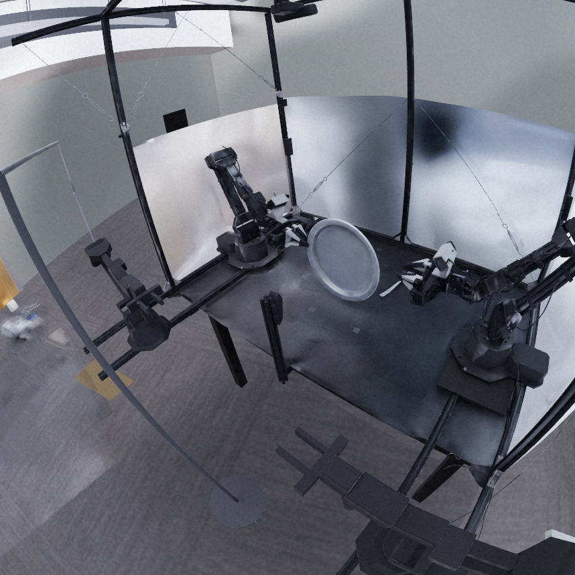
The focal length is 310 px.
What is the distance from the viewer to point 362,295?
890 mm

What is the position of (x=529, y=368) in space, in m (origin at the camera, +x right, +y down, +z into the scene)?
(0.622, 0.209, 0.611)

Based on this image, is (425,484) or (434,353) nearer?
(434,353)

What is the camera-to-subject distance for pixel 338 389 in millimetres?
759

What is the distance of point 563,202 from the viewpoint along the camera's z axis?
0.68 meters

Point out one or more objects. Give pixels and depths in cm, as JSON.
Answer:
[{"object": "plate", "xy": [331, 263], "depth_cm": 94.8}]

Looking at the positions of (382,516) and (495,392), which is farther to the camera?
(495,392)

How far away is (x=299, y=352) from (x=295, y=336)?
64 millimetres

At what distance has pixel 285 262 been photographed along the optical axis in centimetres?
123.9

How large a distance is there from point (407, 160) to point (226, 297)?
0.83 m

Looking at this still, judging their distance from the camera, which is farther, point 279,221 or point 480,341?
point 279,221

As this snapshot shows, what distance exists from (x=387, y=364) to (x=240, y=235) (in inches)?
27.83

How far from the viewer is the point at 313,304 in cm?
102.4

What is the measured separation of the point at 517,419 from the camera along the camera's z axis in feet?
1.91

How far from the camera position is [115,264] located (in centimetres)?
82.0

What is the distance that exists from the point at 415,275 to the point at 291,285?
0.49 metres

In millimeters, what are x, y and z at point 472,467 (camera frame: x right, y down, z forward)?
(411, 403, 523)

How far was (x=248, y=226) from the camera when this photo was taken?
3.835 ft
